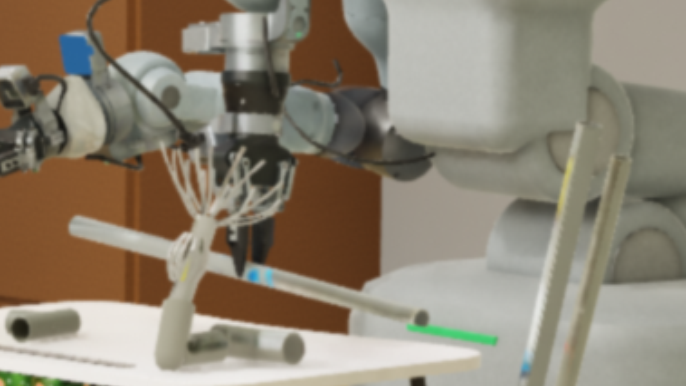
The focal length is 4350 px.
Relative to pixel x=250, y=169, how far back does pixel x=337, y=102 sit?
by 67 cm
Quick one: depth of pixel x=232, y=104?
It's 422 cm away.
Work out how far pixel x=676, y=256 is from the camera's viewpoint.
Maybe 473 cm.
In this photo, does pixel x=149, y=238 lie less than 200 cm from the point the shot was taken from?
No.
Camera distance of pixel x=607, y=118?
I'd say 466 cm.
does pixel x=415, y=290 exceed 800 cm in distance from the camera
No.
